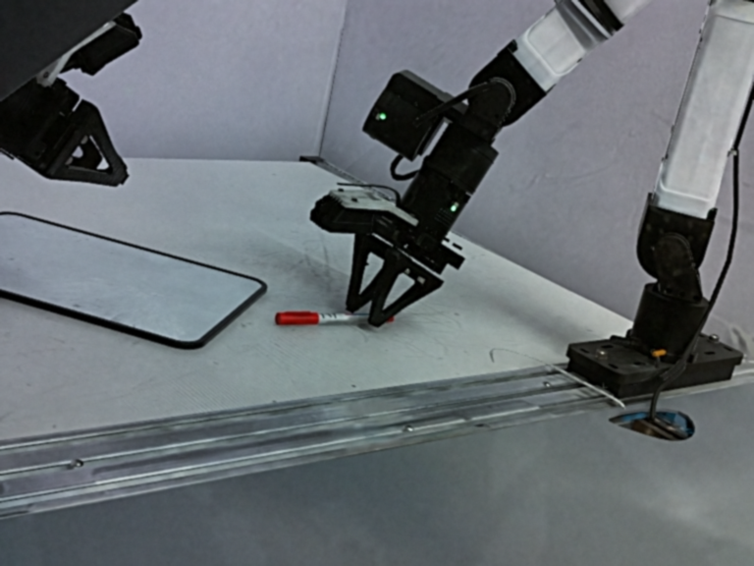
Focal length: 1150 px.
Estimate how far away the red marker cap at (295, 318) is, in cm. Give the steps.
Actual span ~ 4.3 cm
Endpoints: (274, 318), (319, 318)
Apparent span = 319 - 274 = 45 px
Depth = focal length * actual span / apparent span = 1150 * 4.3 / 45 = 109.9 cm
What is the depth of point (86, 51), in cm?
90.6
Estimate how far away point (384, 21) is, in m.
1.677
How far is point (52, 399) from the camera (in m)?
0.843
